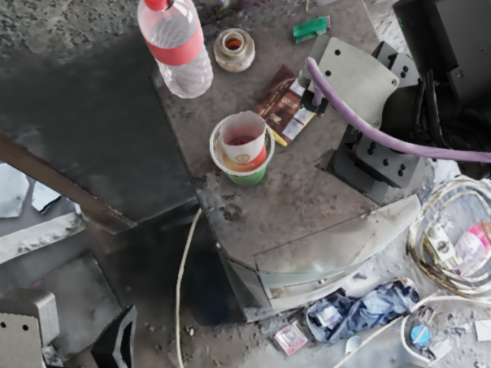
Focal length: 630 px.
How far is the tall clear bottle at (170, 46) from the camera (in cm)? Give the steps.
Real span ~ 6.3 cm
Edges: (151, 53), (203, 35)
Apparent span = sqrt((203 - 151)**2 + (53 - 35)**2) = 55 px
Distance from the camera = focal length * real span / apparent span = 630 * 6.3 / 55 = 72.2 cm
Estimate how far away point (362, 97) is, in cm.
52.0
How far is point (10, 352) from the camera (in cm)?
50.2
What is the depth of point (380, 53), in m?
0.564
